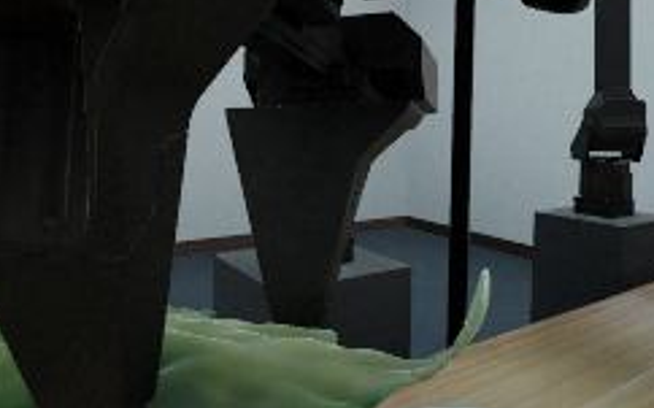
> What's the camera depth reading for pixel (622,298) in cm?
62.6 centimetres
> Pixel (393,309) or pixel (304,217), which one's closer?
pixel (304,217)
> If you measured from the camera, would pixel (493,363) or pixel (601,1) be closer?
pixel (493,363)
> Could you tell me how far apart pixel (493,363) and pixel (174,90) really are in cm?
45.3 centimetres
